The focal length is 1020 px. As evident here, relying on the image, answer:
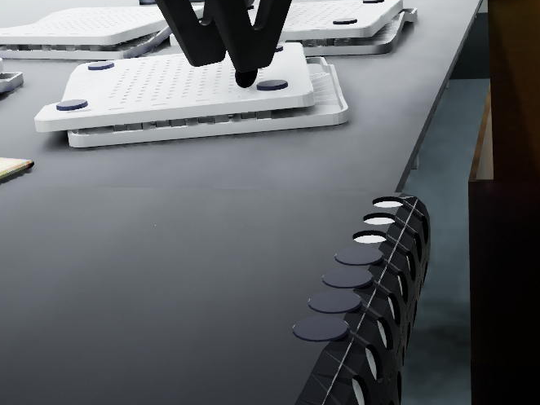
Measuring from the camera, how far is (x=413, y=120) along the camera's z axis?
0.364 m

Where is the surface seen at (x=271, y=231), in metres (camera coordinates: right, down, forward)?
(0.000, 0.007, 0.257)

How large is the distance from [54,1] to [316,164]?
0.501 meters

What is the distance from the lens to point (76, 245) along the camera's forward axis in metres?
0.259

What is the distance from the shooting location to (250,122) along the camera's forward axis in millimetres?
361

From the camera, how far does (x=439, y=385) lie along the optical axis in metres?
1.625

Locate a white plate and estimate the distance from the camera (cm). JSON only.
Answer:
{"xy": [320, 28], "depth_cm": 48.0}

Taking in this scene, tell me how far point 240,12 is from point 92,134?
68mm

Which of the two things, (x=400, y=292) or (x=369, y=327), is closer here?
(x=369, y=327)

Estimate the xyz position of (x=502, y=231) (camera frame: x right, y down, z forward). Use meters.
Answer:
(0.168, 0.021, 0.739)

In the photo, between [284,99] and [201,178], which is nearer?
[201,178]

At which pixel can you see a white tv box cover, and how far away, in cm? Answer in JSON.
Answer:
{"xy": [78, 30], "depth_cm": 54.1}

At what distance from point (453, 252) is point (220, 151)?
1836mm

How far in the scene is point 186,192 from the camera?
293 mm

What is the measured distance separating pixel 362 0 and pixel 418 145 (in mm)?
251

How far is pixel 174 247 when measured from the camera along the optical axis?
0.253m

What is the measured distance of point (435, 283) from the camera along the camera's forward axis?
1994 mm

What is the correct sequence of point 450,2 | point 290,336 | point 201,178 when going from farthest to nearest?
point 450,2, point 201,178, point 290,336

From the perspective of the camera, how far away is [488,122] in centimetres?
89.2
